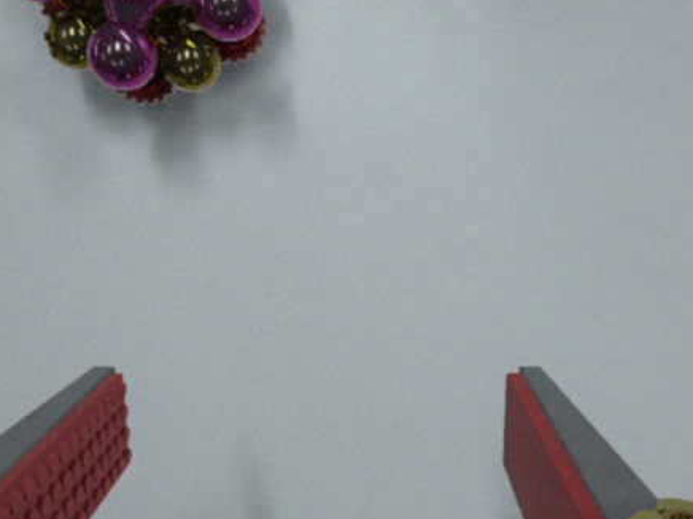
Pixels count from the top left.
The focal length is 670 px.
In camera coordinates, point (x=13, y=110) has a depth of 23.4 cm.
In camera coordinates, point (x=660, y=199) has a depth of 23.7 cm.
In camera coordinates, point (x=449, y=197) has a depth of 23.7 cm.
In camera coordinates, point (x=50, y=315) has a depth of 24.1 cm.
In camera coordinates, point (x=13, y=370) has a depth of 24.3 cm.
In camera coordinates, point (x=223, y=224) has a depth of 23.8 cm.
